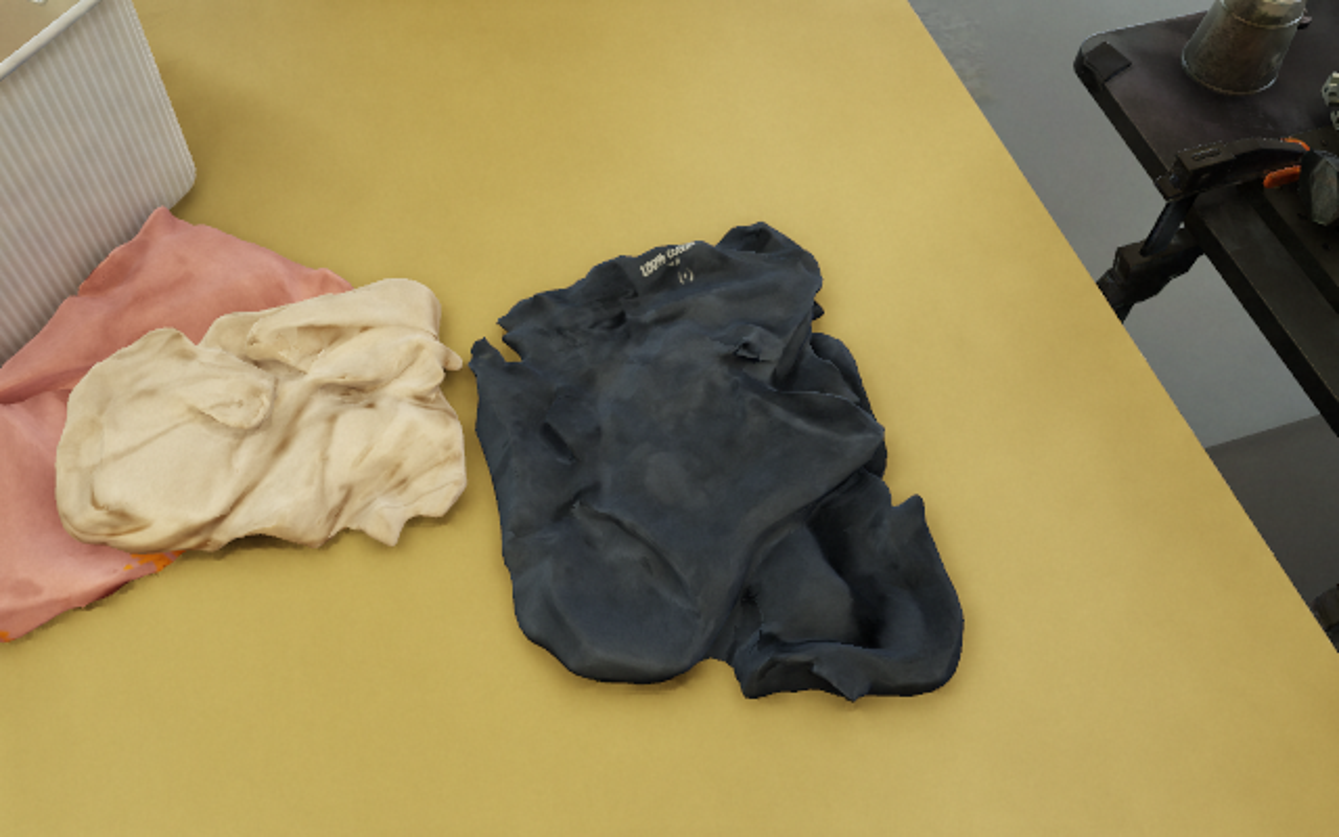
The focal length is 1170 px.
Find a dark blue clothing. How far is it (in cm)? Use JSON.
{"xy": [681, 534], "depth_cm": 59.6}
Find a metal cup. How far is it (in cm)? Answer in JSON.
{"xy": [1239, 57], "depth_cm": 78.3}
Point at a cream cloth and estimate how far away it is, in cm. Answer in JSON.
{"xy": [306, 388], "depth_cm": 64.4}
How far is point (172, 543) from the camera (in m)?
0.599
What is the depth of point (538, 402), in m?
0.646
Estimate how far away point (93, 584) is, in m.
0.593
